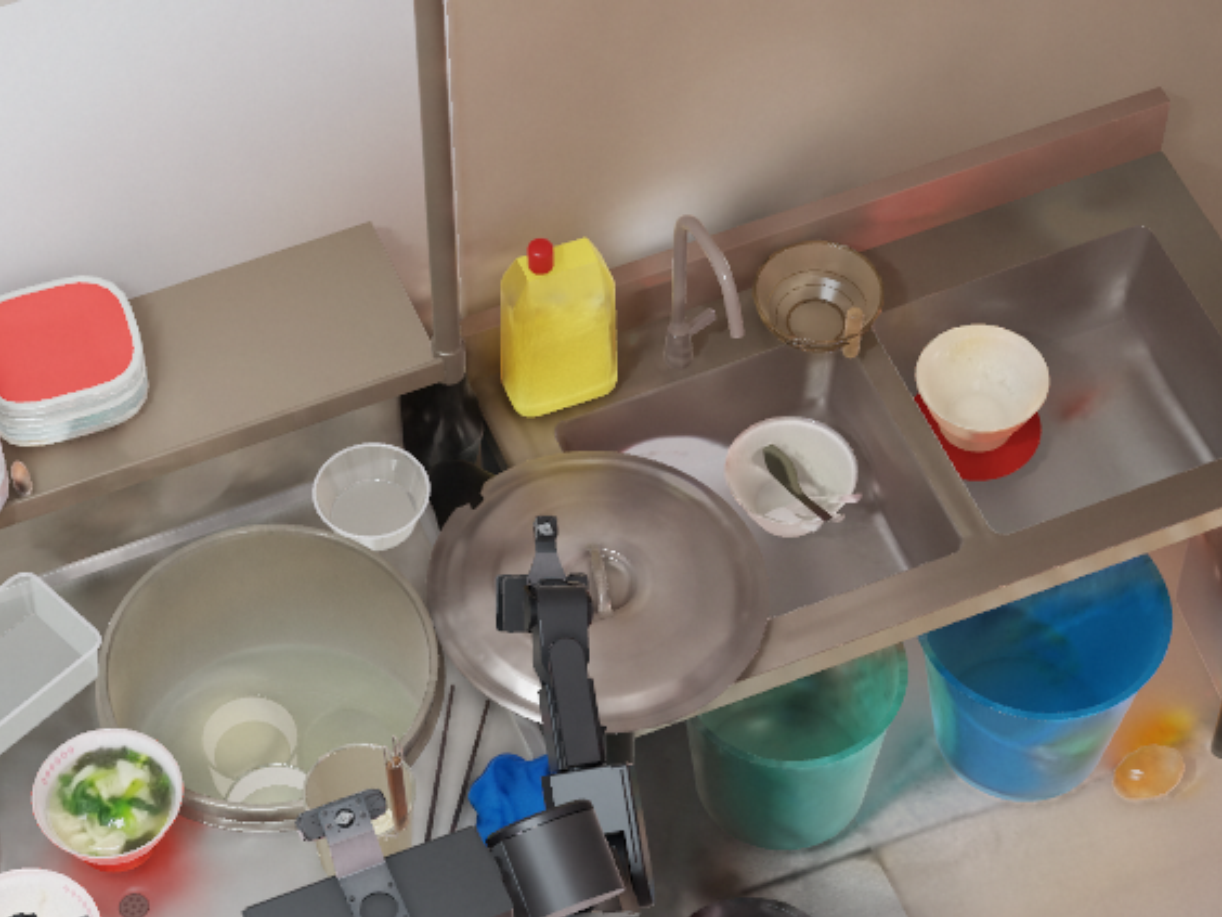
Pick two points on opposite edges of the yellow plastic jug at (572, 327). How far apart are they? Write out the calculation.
True size ≈ 14.5 cm
Edges: (501, 327), (614, 327)
Size in pixels = 614 - 501 = 113 px
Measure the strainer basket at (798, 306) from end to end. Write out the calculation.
True size ≈ 17.4 cm
Edges: (754, 280), (881, 312)
Size in pixels = sqrt((881 - 754)^2 + (312 - 280)^2) = 131 px
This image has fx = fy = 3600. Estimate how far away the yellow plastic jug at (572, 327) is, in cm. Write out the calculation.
Depth = focal length * true size / size in pixels = 3600 * 14.5 / 113 = 461.9 cm
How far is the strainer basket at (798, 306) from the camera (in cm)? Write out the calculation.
Depth = focal length * true size / size in pixels = 3600 * 17.4 / 131 = 478.2 cm
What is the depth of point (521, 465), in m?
4.62
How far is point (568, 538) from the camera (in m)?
4.53
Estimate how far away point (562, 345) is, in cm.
457.9
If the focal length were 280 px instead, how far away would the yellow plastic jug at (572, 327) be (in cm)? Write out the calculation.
Depth = focal length * true size / size in pixels = 280 * 14.5 / 113 = 35.9 cm
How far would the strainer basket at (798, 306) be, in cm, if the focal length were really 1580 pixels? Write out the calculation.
Depth = focal length * true size / size in pixels = 1580 * 17.4 / 131 = 209.9 cm
